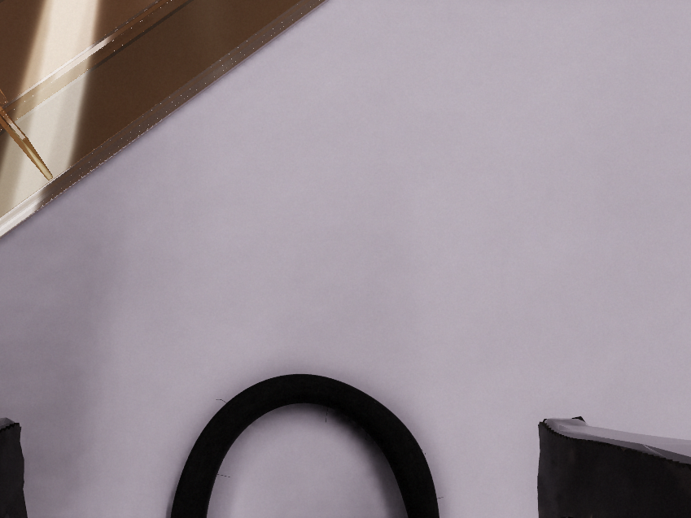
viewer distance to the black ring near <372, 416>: 16 cm
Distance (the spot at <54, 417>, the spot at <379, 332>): 6 cm
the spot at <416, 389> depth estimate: 17 cm
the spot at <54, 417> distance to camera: 17 cm
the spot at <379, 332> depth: 18 cm
